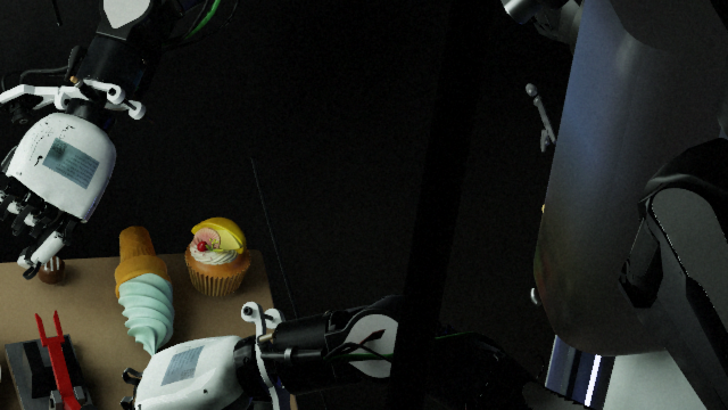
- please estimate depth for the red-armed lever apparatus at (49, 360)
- 2.01 m
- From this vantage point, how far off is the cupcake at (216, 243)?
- 2.10 m
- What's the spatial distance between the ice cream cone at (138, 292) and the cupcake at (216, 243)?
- 0.10 m
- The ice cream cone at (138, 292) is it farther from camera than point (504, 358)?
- yep
